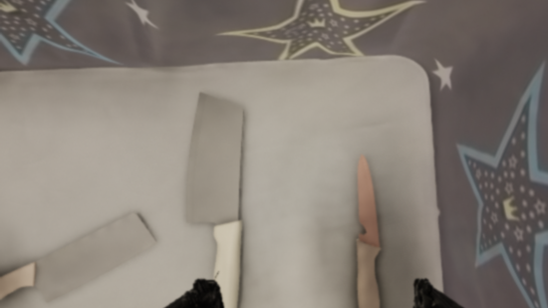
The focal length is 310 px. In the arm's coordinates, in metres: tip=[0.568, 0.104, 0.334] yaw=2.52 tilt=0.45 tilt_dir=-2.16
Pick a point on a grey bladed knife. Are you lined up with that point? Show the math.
Grey bladed knife: pixel (130, 234)
Going straight down, the gripper lands at: (320, 218)
Gap right in the picture ≈ -0.224 m
Gap up in the picture ≈ -0.021 m
Picture right, in the arm's axes = (cos(yaw), sin(yaw)) = (cos(2.52), sin(2.52)) = (-0.813, 0.582)
Picture up, in the arm's axes = (-sin(yaw), cos(yaw)) = (-0.582, -0.813)
Move = gap right × picture right + gap up × picture up = -0.224 × (-0.813, 0.582) + (-0.021) × (-0.582, -0.813) = (0.194, -0.113) m
New position = tip + move = (0.568, 0.104) + (0.194, -0.113) = (0.762, -0.009) m
Length of the move = √(0.194² + (-0.113)²) = 0.225 m
Lined up (within 0.02 m)? 0.225 ≥ 0.02, so no
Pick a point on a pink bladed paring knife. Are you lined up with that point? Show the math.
Pink bladed paring knife: pixel (367, 273)
Going straight down, the gripper lands at: (320, 218)
Gap right in the picture ≈ 0.054 m
Gap up in the picture ≈ -0.061 m
Picture right, in the arm's axes = (cos(yaw), sin(yaw)) = (cos(2.52), sin(2.52)) = (-0.813, 0.582)
Picture up, in the arm's axes = (-sin(yaw), cos(yaw)) = (-0.582, -0.813)
Move = gap right × picture right + gap up × picture up = 0.054 × (-0.813, 0.582) + (-0.061) × (-0.582, -0.813) = (-0.008, 0.081) m
New position = tip + move = (0.568, 0.104) + (-0.008, 0.081) = (0.560, 0.185) m
Length of the move = √((-0.008)² + 0.081²) = 0.081 m
Lined up (within 0.02 m)? 0.081 ≥ 0.02, so no
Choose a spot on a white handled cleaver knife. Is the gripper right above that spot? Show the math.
White handled cleaver knife: pixel (213, 174)
Going straight down, the gripper lands at: (320, 218)
Gap right in the picture ≈ -0.127 m
Gap up in the picture ≈ 0.050 m
Picture right, in the arm's axes = (cos(yaw), sin(yaw)) = (cos(2.52), sin(2.52)) = (-0.813, 0.582)
Picture up, in the arm's axes = (-sin(yaw), cos(yaw)) = (-0.582, -0.813)
Move = gap right × picture right + gap up × picture up = -0.127 × (-0.813, 0.582) + 0.050 × (-0.582, -0.813) = (0.074, -0.115) m
New position = tip + move = (0.568, 0.104) + (0.074, -0.115) = (0.642, -0.011) m
Length of the move = √(0.074² + (-0.115)²) = 0.137 m
Lined up (within 0.02 m)? 0.137 ≥ 0.02, so no
